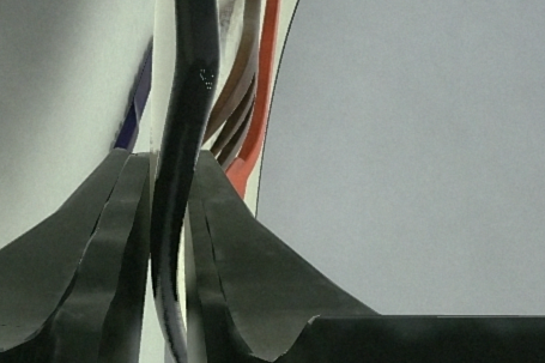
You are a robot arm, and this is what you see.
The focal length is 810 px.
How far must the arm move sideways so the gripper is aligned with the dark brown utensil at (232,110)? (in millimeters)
14 mm right
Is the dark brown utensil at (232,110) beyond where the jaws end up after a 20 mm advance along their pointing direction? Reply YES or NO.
YES
